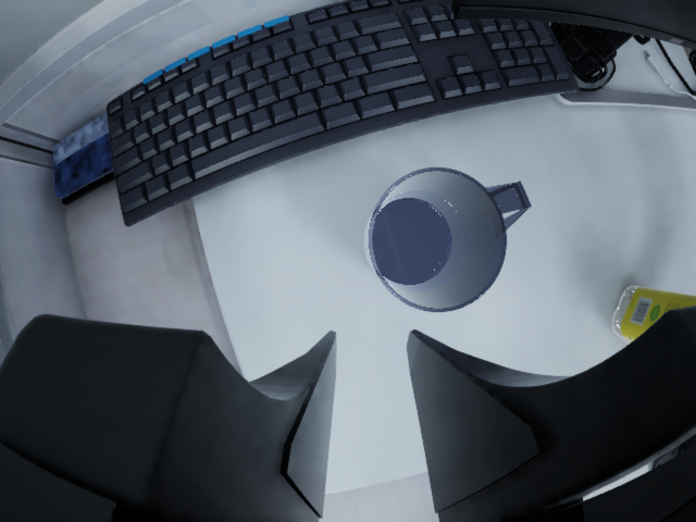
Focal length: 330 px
| sideways offset of the black keyboard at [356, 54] from fingertips | 0.3 centimeters left |
| distance, fingertips to pixel [601, 220] | 27.9 centimeters |
| fingers to the black keyboard forward along the gripper's pointing direction | 20.2 centimeters |
| pixel [443, 3] ahead of fingertips along the gripper's axis | 23.9 centimeters |
| pixel [443, 3] L-R distance from jaws | 7.5 centimeters right |
| range to pixel [438, 320] from gripper tips | 14.6 centimeters |
